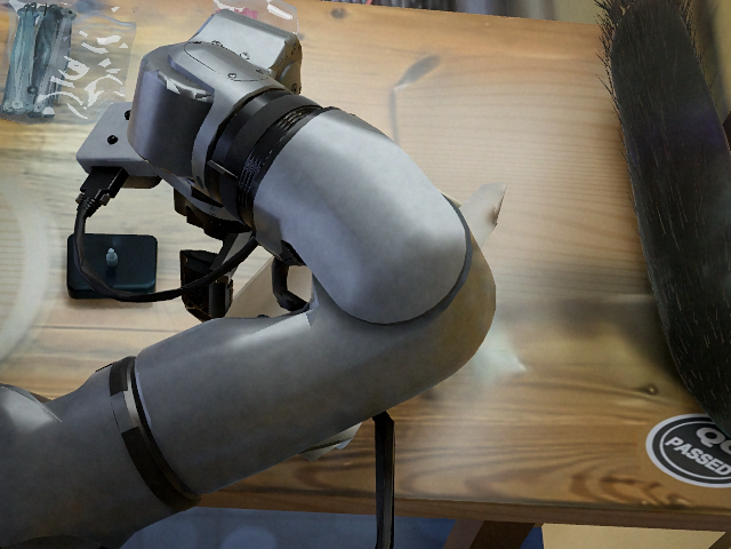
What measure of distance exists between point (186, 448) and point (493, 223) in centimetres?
40.9

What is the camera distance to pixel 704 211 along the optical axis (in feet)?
2.815

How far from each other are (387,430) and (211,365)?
0.258ft

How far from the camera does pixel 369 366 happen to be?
1.564 feet

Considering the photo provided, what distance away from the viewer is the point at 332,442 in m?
0.738

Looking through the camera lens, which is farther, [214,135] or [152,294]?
[152,294]

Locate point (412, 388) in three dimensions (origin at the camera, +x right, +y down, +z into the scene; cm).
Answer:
(1.9, 4.5, 48.6)

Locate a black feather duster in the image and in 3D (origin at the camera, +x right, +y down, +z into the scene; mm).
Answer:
[673, 237], at (214, -26, 857)

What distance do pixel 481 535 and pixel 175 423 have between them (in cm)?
76.3

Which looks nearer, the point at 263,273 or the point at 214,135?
the point at 214,135

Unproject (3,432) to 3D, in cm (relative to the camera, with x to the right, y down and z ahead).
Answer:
(-14.3, 6.3, 48.7)

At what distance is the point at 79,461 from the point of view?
48.1 cm

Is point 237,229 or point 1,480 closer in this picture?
point 1,480

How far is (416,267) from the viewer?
18.59 inches

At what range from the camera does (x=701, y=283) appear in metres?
0.837

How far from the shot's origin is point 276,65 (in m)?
0.585

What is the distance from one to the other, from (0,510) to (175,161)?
6.70 inches

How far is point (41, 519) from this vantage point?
18.78 inches
